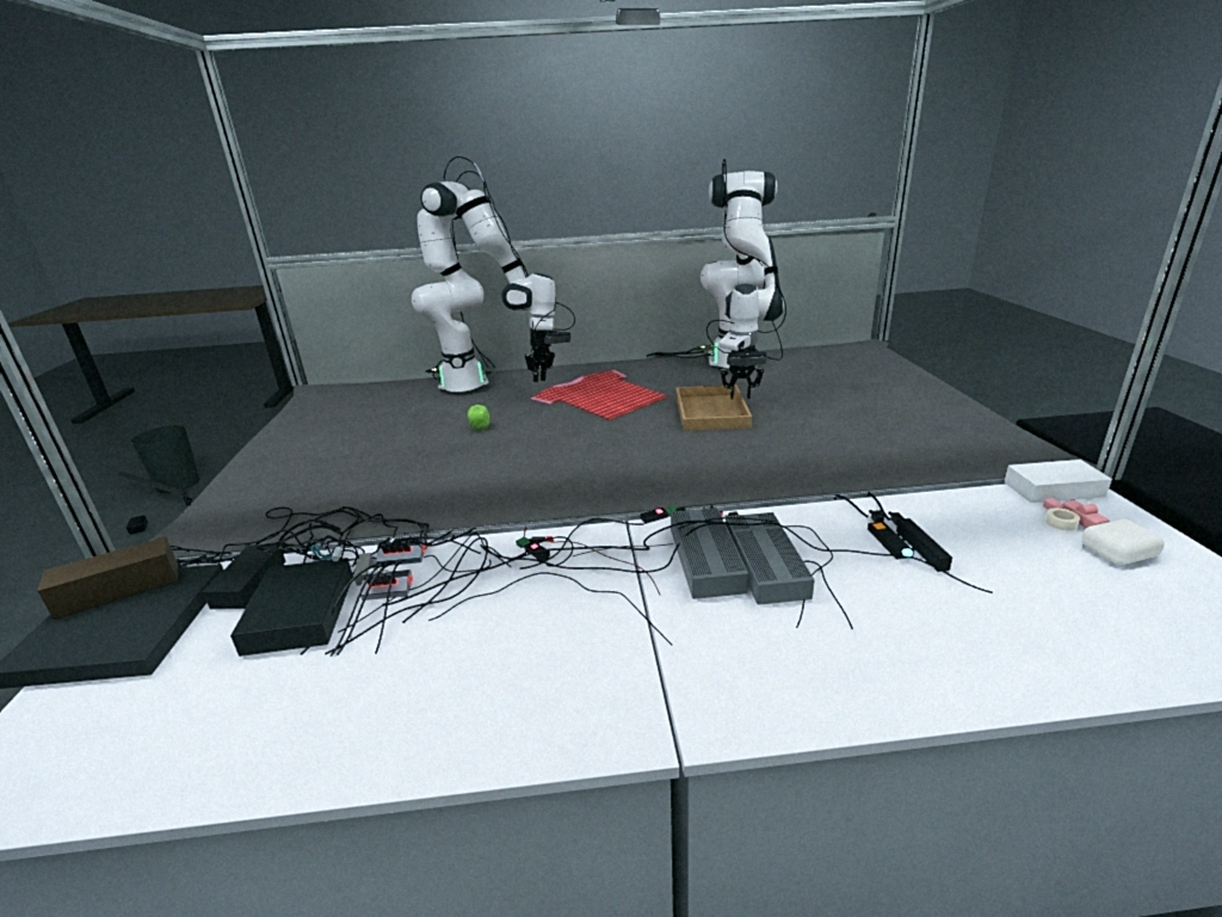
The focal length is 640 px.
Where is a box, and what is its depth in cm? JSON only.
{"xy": [709, 404], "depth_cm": 218.4}
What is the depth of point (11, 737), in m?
1.070
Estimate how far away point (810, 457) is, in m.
1.798
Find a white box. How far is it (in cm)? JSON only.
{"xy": [1047, 475], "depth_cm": 156.2}
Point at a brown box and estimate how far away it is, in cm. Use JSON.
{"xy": [84, 574], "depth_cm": 128.6}
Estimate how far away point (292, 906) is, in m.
1.041
